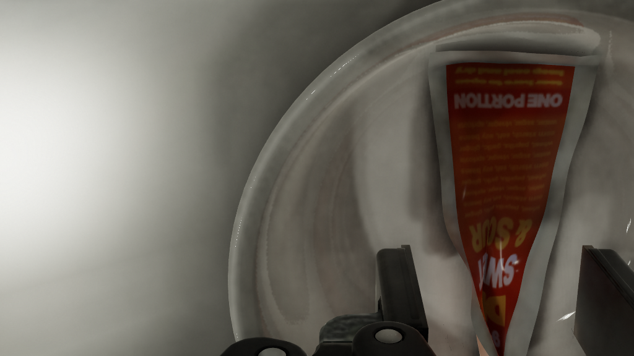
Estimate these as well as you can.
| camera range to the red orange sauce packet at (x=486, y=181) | 179 millimetres |
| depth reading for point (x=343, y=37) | 182 millimetres |
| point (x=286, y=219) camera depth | 167 millimetres |
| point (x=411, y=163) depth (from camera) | 184 millimetres |
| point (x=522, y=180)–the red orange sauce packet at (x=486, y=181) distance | 9 millimetres |
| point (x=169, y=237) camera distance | 199 millimetres |
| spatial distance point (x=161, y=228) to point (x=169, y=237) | 3 millimetres |
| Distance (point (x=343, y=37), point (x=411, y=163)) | 36 millimetres |
